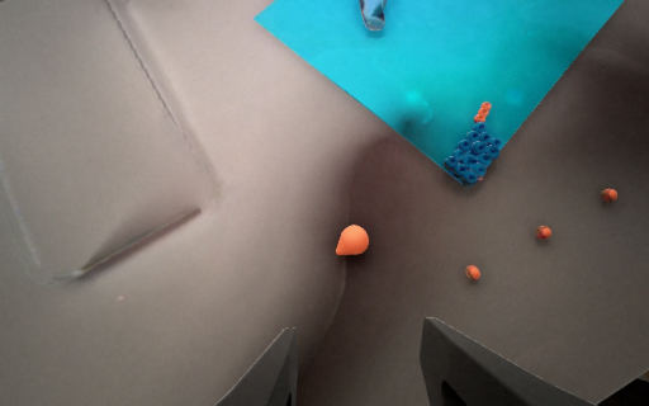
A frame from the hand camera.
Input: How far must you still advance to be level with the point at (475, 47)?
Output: 119 mm.
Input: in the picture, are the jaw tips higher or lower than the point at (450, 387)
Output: Higher.
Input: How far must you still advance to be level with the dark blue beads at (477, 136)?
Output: 86 mm.
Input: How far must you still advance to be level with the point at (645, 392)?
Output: 119 mm.
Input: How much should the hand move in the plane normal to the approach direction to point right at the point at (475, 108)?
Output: Right 70 mm, up 60 mm.
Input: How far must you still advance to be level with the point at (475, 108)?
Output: 99 mm.
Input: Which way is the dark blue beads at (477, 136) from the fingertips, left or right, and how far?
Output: Right 66 mm.
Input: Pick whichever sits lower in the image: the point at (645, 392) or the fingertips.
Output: The point at (645, 392).
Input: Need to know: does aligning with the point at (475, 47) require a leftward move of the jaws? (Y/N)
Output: N.
